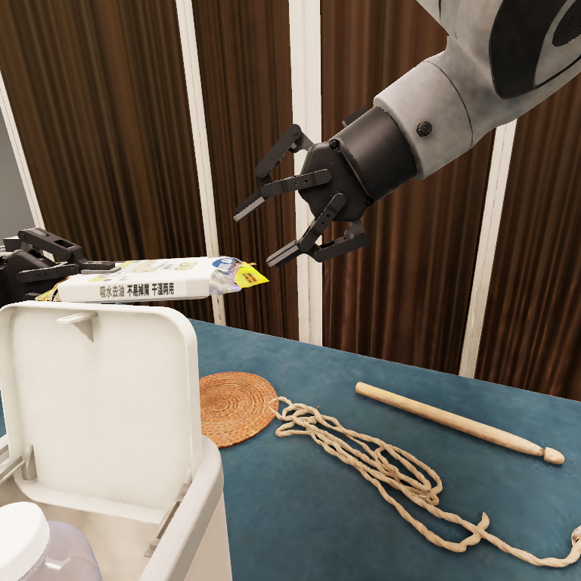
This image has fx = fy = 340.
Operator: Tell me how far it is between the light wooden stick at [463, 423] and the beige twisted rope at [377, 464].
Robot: about 12.2 centimetres
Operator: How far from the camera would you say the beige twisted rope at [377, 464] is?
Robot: about 37.0 centimetres
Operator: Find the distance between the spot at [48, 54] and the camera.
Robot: about 96.0 centimetres
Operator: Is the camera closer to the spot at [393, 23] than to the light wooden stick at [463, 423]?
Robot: no
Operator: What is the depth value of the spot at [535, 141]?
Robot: about 79.5 centimetres
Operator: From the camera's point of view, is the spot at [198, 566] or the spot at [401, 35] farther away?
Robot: the spot at [401, 35]
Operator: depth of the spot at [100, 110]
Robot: about 103.4 centimetres
